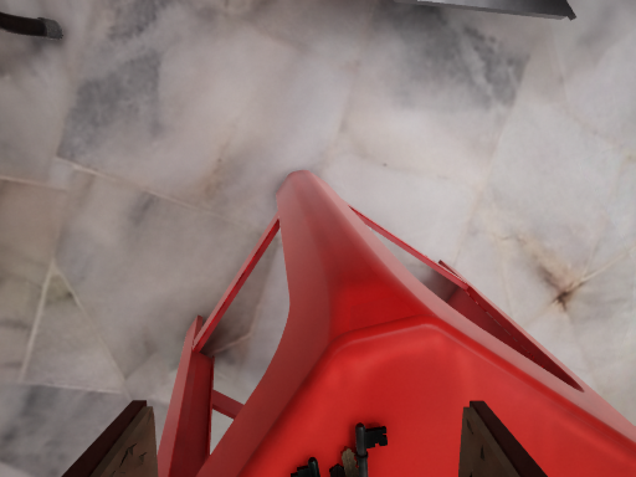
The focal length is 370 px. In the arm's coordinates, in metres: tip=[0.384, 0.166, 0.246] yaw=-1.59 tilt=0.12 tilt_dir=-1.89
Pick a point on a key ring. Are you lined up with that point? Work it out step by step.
Key ring: pixel (365, 441)
Spot straight below the gripper: (283, 230)
Gap right in the picture ≈ 0.033 m
Gap up in the picture ≈ -0.058 m
Picture right, in the arm's axes = (cos(yaw), sin(yaw)) = (cos(-1.59), sin(-1.59)) = (-0.019, -1.000)
Picture up, in the arm's axes = (-sin(yaw), cos(yaw)) = (1.000, -0.019)
Move = gap right * picture right + gap up * picture up = 0.033 * (-0.019, -1.000) + (-0.058) * (1.000, -0.019) = (-0.059, -0.032) m
New position = tip + move = (0.384, 0.166) + (-0.059, -0.032) = (0.325, 0.134) m
Length of the move = sqrt((-0.059)^2 + (-0.032)^2) = 0.067 m
Lined up (within 0.02 m)? 0.067 >= 0.02, so no
